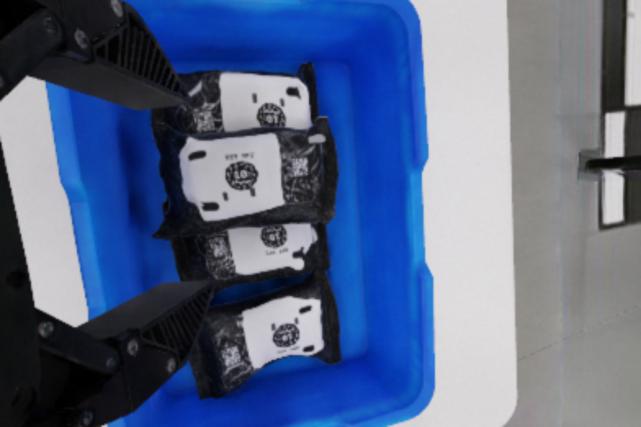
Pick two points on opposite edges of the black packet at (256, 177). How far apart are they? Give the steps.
Physical size ≈ 12.7 cm
Edge pixels: (162, 181), (338, 174)
Apparent size = sqrt((338 - 162)^2 + (181 - 174)^2) = 176 px
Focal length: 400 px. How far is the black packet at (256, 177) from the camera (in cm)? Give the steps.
Distance from the camera = focal length * physical size / apparent size = 400 * 12.7 / 176 = 28.9 cm
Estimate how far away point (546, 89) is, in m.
1.374
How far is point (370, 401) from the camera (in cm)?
32.6
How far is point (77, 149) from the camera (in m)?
0.230
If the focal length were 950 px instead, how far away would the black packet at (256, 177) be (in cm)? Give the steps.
Distance from the camera = focal length * physical size / apparent size = 950 * 12.7 / 176 = 68.6 cm
